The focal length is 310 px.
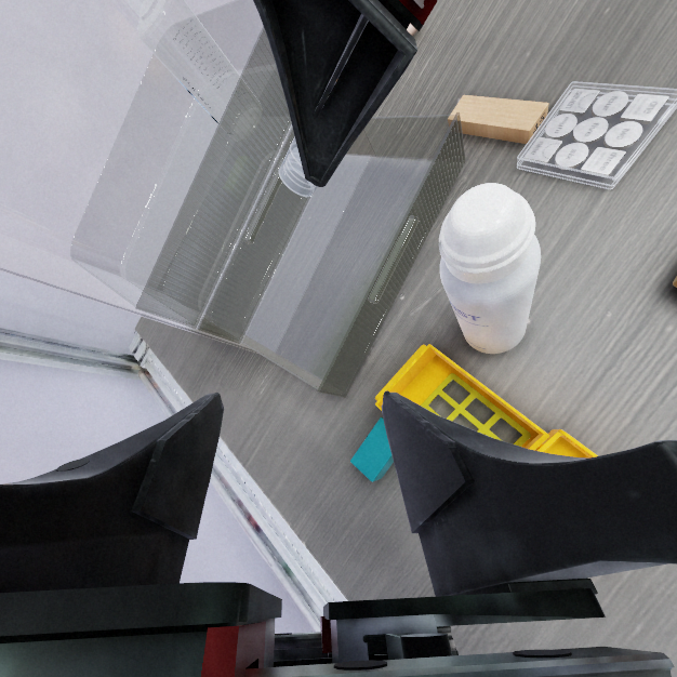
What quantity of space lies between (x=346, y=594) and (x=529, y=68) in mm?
481

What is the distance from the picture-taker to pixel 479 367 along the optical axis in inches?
9.85

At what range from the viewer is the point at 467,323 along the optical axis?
7.55 inches

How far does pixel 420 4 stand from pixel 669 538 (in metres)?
0.169

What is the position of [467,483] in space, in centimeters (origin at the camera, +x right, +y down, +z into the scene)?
(3.3, 3.9, 8.0)

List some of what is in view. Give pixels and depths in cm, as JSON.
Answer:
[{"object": "clear bottle", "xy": [173, 31], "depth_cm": 20.7}, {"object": "wooden block", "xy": [489, 119], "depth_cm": 28.9}, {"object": "white bottle", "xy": [508, 299], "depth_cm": 14.9}]

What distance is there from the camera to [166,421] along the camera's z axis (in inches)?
3.96

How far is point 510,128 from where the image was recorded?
0.278m

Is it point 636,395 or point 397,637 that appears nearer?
point 397,637

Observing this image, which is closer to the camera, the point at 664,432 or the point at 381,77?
the point at 381,77

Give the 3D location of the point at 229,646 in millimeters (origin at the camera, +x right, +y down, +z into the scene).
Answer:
(-9, 26, 23)

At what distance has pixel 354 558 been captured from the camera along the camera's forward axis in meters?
0.249

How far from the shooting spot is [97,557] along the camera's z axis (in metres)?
0.059

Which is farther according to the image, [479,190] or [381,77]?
[381,77]

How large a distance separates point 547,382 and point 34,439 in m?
0.499

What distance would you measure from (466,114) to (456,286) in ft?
0.773

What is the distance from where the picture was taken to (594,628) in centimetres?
18.2

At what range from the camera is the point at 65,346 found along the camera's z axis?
457 millimetres
